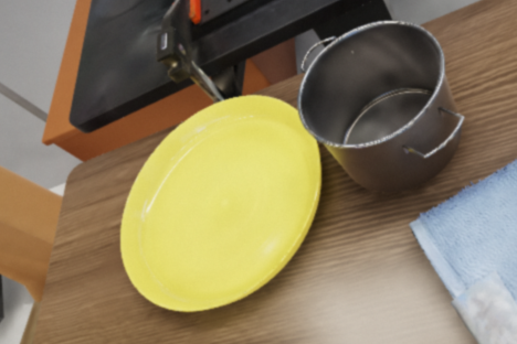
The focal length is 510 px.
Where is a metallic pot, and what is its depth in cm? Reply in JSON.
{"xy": [359, 103], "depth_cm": 39.0}
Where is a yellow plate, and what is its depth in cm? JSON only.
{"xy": [232, 189], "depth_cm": 41.2}
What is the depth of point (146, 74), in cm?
49.5
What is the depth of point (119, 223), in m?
0.463
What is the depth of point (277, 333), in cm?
34.3
